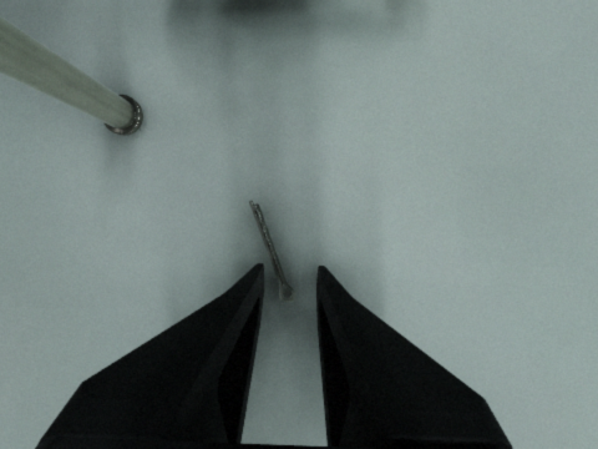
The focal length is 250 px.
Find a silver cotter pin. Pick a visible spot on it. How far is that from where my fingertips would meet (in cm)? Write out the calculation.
Where the fingertips would meet: pixel (290, 276), depth ≈ 11.6 cm
Silver cotter pin: pixel (268, 238), depth ≈ 11.8 cm
Ahead = object depth - fingertip depth = 11.8 - 11.6 = 0.2 cm
Right of the fingertips ≈ -1.0 cm
Down from the fingertips ≈ -1.7 cm
Straight-line distance = √(ahead² + right² + down²) = √(0.2² + (-1.0)² + (-1.7)²) = 2.0 cm
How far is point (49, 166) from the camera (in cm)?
12.0
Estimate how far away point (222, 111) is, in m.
0.119
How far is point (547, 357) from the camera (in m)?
0.125
